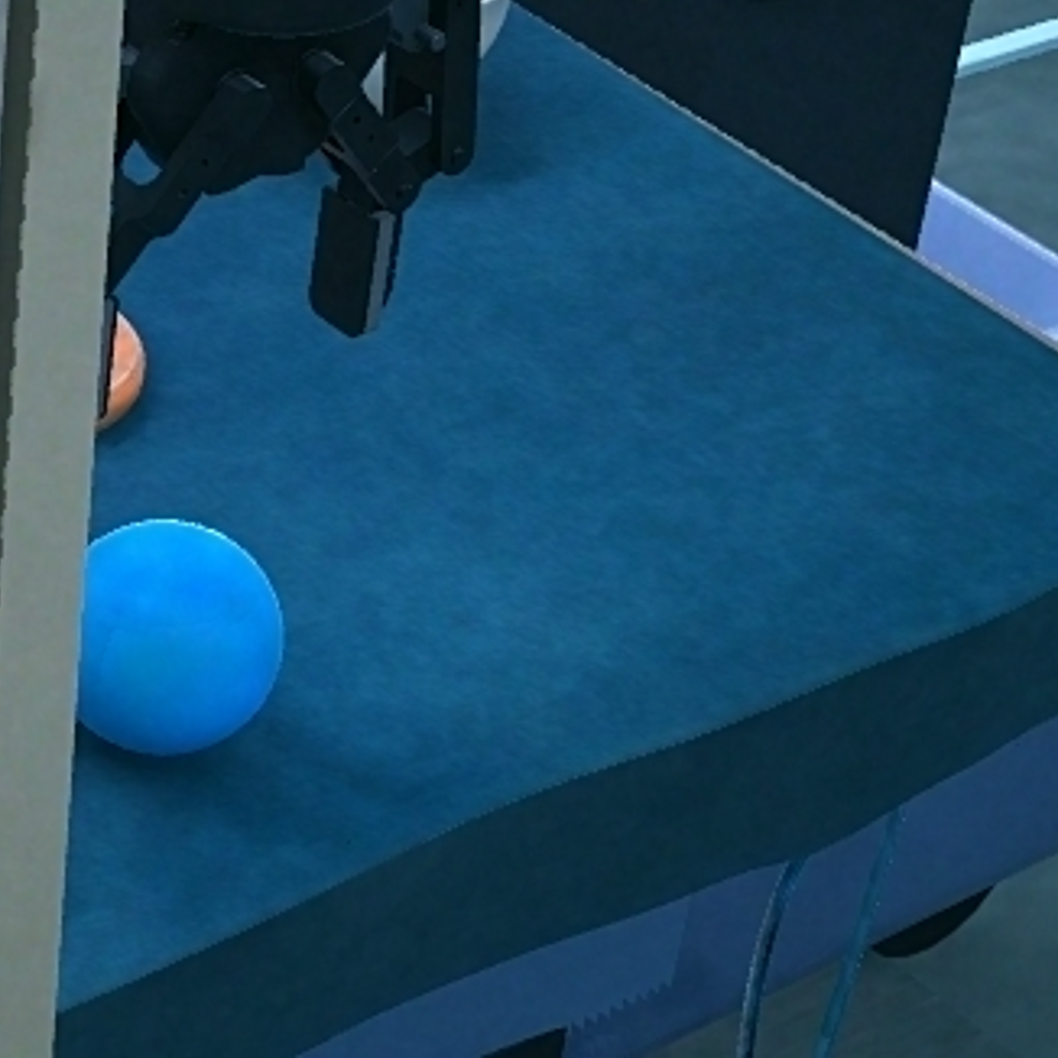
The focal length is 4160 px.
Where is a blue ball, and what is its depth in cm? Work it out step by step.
Position in the image: (176, 686)
Edges: (173, 755), (189, 522)
Span in pixels = √((189 - 173)² + (755 - 522)²) = 234 px
True span ≈ 6.3 cm
Distance = focal length × true span / span in pixels = 4160 × 6.3 / 234 = 112.0 cm
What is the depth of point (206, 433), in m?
1.27
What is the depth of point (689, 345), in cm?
134.9
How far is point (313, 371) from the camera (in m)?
1.31
